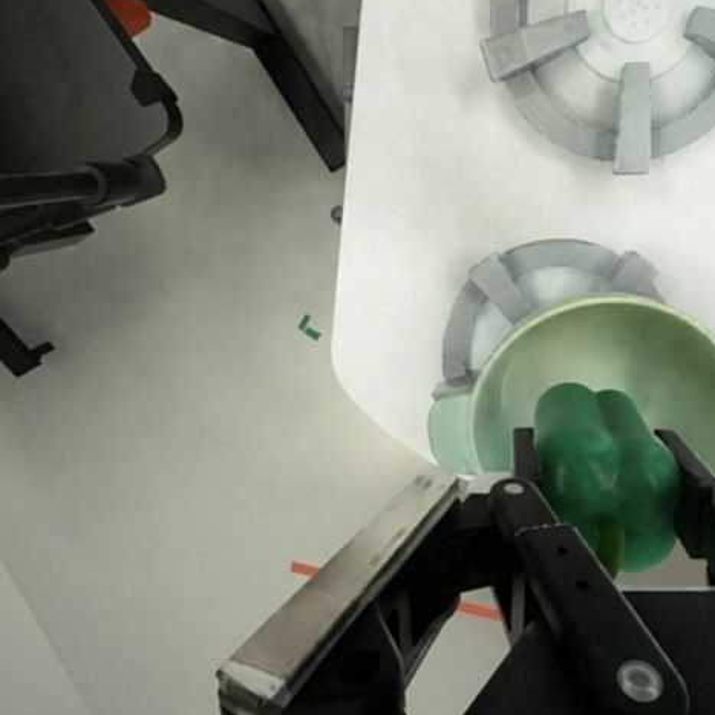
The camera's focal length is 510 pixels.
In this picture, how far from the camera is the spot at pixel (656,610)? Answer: Approximately 7.8 cm
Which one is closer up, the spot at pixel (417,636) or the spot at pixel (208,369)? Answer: The spot at pixel (417,636)
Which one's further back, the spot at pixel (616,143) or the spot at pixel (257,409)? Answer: The spot at pixel (257,409)
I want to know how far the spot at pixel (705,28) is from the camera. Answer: Approximately 17.4 cm
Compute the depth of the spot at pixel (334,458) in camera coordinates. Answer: Approximately 144.8 cm
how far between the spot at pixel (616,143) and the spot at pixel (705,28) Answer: Approximately 5.7 cm
